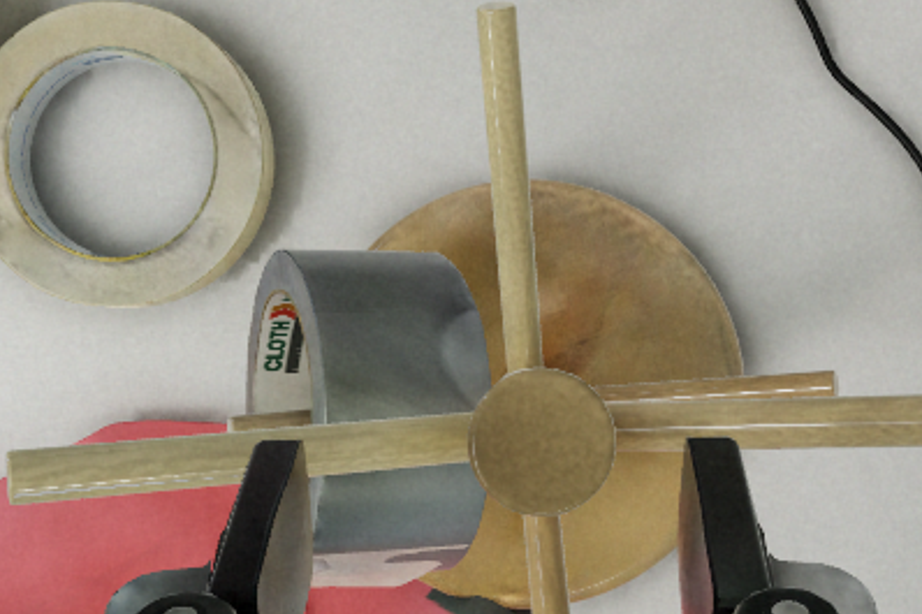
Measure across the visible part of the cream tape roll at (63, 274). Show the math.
Real span ≈ 11.6 cm
Edges: (115, 0), (115, 307)
Span in the image = 307 - 0 = 307 px
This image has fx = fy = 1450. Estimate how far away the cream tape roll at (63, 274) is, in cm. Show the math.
Distance = focal length × real span / span in the image = 1450 × 11.6 / 307 = 54.8 cm
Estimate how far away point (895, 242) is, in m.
0.57
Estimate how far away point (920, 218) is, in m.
0.57
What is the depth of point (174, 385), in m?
0.57
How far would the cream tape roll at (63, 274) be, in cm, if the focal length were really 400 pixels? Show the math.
Distance = focal length × real span / span in the image = 400 × 11.6 / 307 = 15.1 cm
